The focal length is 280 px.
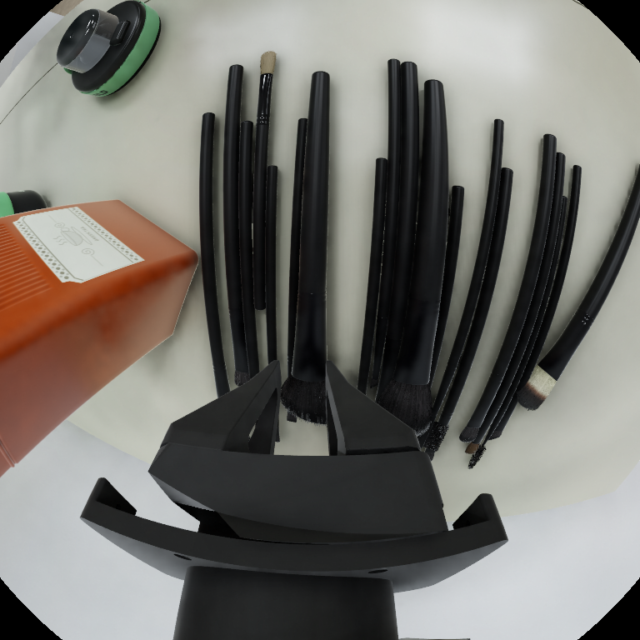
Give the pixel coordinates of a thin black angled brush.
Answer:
(567, 240)

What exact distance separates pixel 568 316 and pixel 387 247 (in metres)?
0.12

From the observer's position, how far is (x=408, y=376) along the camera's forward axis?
0.13m

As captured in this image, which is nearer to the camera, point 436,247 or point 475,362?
point 436,247

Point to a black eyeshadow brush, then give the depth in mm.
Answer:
[483,303], 122 mm

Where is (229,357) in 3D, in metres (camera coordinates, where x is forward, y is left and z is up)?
(0.169, 0.056, -0.024)

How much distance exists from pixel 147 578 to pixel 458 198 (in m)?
0.34

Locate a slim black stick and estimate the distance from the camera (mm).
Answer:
[263,97], 103 mm

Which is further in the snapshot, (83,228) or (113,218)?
(113,218)

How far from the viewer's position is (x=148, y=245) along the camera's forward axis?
12.1 centimetres

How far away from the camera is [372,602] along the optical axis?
0.123 ft

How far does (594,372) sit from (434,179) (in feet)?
0.56

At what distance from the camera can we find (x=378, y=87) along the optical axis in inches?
3.88

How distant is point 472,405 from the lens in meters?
0.15

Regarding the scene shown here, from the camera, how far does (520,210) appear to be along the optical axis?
4.23 inches

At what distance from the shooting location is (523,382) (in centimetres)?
13.4

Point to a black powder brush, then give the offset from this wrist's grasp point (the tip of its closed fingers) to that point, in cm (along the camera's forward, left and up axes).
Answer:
[431,238], offset (-3.2, -5.6, 6.0)

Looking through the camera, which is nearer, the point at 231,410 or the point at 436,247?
the point at 231,410

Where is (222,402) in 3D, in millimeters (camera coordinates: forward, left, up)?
(85, 31, -27)

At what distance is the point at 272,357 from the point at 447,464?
14.8 cm

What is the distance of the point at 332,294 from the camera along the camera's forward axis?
14.2 centimetres
